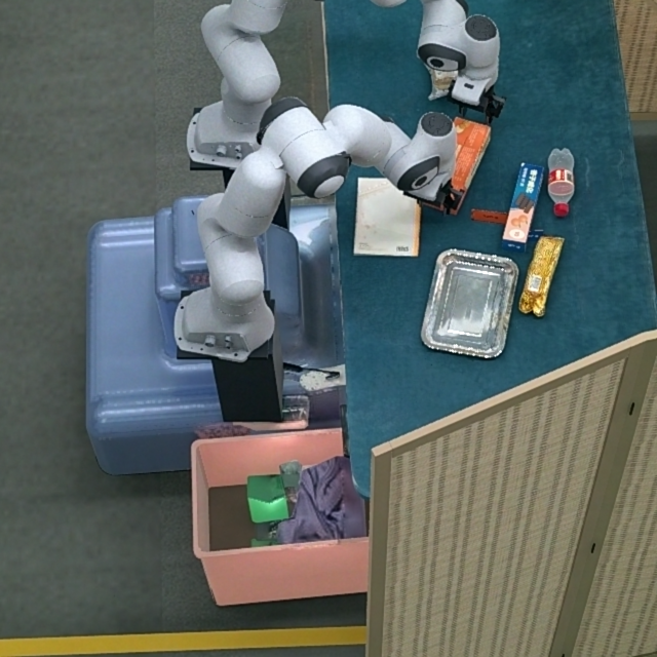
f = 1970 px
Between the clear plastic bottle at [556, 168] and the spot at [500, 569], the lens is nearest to the spot at [500, 569].
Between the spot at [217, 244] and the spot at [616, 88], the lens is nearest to the spot at [217, 244].
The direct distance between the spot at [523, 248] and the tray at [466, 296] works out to 0.17 metres.
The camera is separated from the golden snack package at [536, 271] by 4.40 metres.
